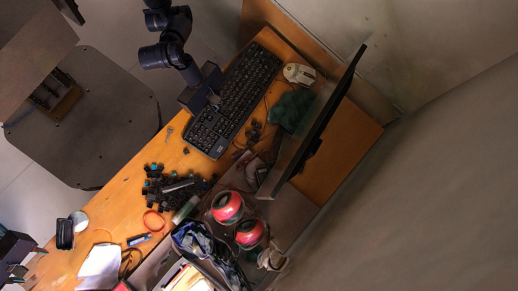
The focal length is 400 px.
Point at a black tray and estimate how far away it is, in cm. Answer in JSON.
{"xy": [64, 233], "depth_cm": 126.6}
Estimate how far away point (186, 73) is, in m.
1.115
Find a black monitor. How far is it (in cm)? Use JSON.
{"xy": [328, 100], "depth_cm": 107.4}
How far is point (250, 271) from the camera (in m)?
1.307
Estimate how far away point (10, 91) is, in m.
0.962
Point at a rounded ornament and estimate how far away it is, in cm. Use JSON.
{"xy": [229, 210], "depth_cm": 117.9}
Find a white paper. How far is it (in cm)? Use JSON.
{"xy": [102, 275], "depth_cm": 126.4}
